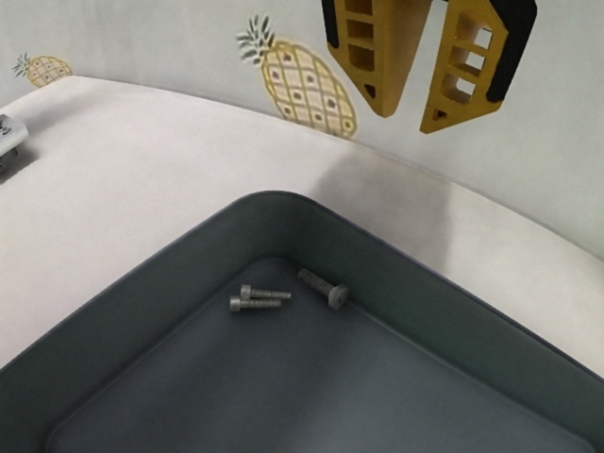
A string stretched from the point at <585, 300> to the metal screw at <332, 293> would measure 222 millimeters.
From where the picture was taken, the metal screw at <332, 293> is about 137 millimeters away.
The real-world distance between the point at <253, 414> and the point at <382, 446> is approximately 55 millimeters.
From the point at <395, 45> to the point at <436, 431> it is 160 millimeters.
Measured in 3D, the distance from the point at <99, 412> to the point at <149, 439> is 26 millimeters.
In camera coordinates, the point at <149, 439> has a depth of 86 millimeters.
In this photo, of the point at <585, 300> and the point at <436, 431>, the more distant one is the point at <585, 300>.
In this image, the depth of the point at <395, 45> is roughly 95 millimeters.
